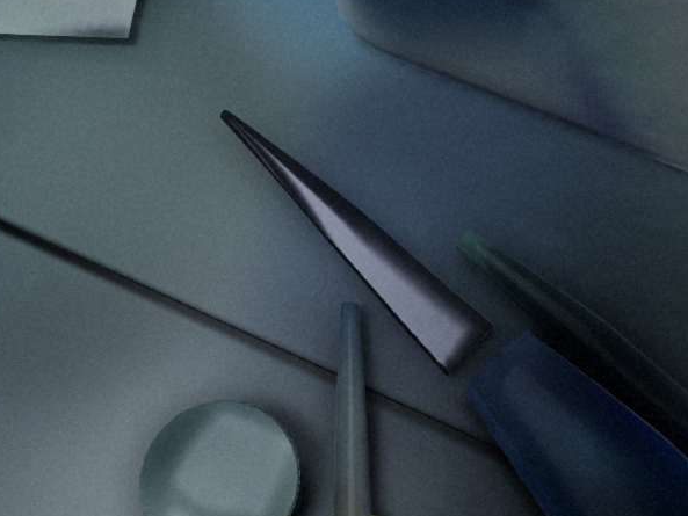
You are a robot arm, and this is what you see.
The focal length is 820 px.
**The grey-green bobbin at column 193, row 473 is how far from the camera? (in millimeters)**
Depth: 101 mm.

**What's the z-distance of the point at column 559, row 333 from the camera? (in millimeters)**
About 115 mm from the camera.

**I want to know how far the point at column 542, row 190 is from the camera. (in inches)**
Close to 5 in.

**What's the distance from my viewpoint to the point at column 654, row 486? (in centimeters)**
Maybe 10 cm.

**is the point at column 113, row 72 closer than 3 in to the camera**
No

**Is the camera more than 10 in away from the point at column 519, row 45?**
No

